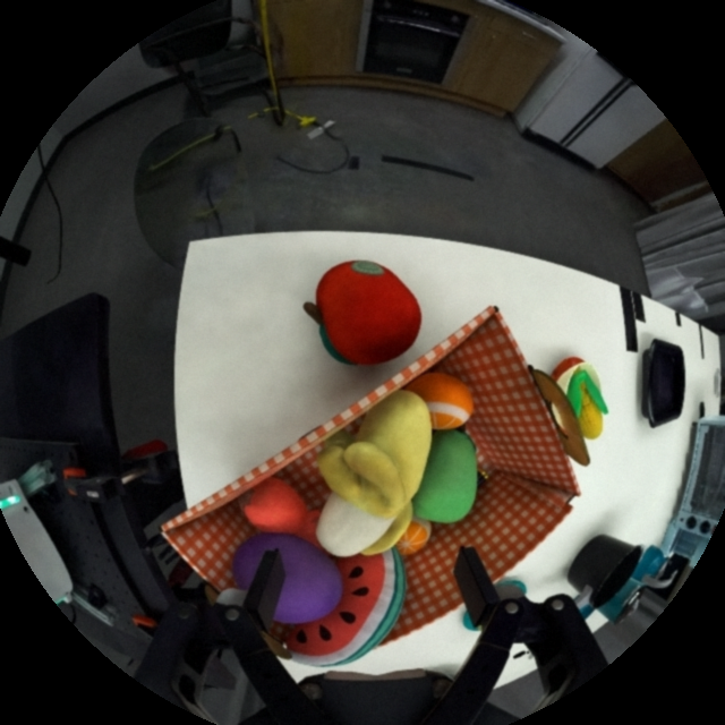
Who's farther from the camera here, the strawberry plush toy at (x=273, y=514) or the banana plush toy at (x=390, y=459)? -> The strawberry plush toy is further.
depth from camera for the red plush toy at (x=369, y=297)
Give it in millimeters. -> It's roughly 156mm from the lens.
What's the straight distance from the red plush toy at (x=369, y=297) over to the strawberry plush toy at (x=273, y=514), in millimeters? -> Around 159mm, point to point.
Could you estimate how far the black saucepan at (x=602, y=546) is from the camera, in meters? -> Roughly 0.222m.
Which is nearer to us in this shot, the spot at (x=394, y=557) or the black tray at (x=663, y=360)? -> I'd say the spot at (x=394, y=557).
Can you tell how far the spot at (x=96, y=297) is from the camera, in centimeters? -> It's roughly 17.4cm from the lens.
